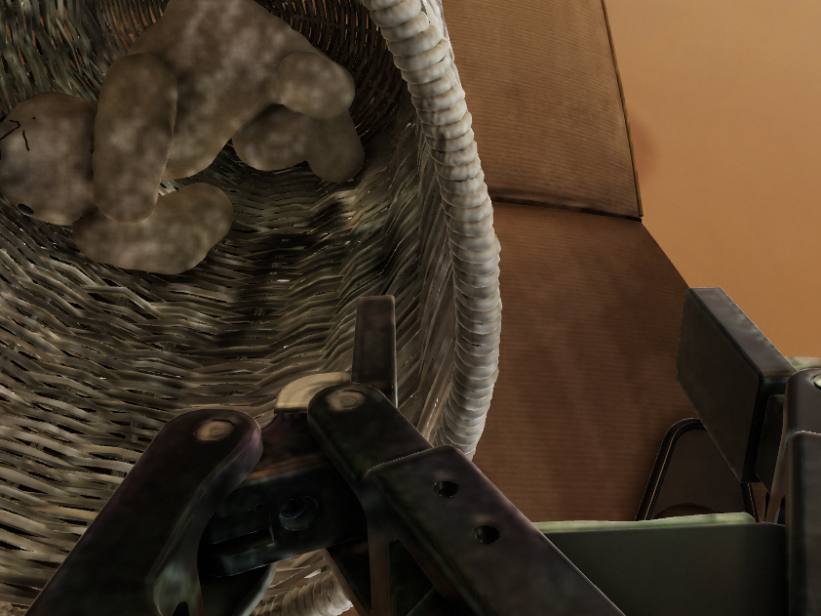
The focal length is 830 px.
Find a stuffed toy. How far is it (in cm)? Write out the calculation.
Position in the image: (163, 125)
Edges: (64, 225), (316, 48)
Apparent size = √((316 − 64)² + (225 − 48)²) = 308 px
Real size ≈ 13.5 cm
Depth = focal length × real size ÷ apparent size = 830 × 13.5 ÷ 308 = 36.4 cm
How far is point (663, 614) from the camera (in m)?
0.087
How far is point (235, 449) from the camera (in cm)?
11.1
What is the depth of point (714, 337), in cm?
15.3
